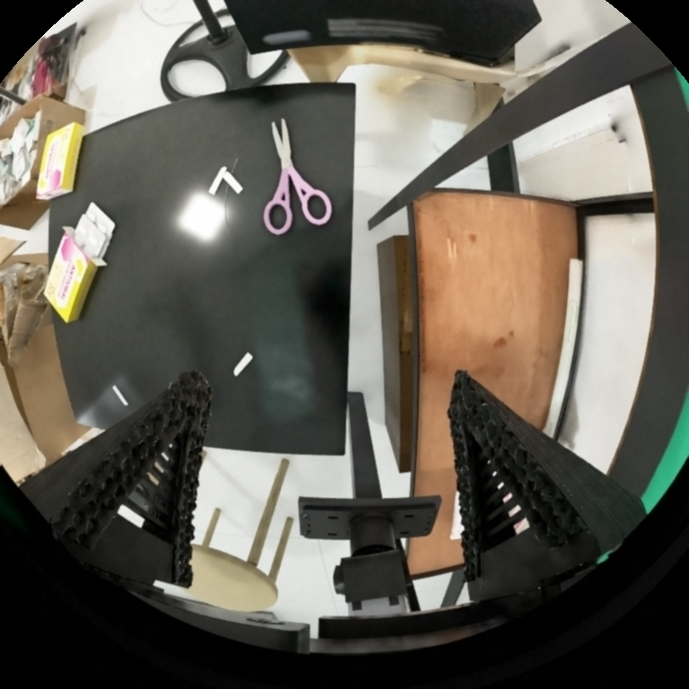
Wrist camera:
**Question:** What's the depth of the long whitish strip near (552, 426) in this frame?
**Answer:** Roughly 473mm

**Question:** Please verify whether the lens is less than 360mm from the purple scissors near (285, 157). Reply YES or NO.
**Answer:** YES

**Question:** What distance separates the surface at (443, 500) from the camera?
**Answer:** Roughly 543mm

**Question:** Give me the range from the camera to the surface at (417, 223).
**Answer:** Roughly 386mm

